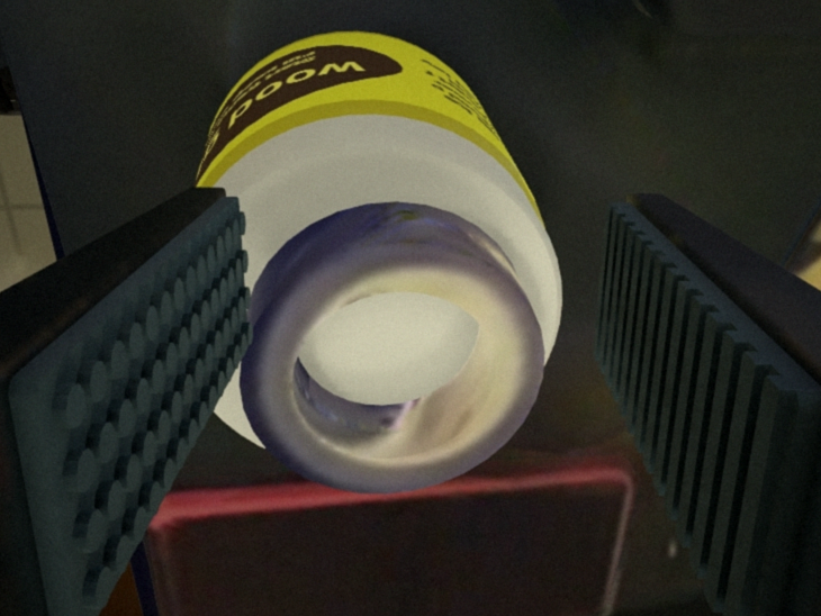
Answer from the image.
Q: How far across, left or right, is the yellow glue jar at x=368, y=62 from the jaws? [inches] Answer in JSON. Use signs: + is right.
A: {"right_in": -0.5}
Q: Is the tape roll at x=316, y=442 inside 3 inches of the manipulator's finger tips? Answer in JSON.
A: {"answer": true}
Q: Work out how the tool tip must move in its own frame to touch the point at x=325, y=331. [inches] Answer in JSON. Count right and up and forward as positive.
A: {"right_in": -0.8, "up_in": -0.9, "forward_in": 1.5}
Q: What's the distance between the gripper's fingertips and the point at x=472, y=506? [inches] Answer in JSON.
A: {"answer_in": 7.2}
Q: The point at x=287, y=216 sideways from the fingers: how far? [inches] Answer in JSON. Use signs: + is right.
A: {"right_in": -1.0}
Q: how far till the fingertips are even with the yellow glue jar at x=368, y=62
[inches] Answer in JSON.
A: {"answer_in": 2.9}
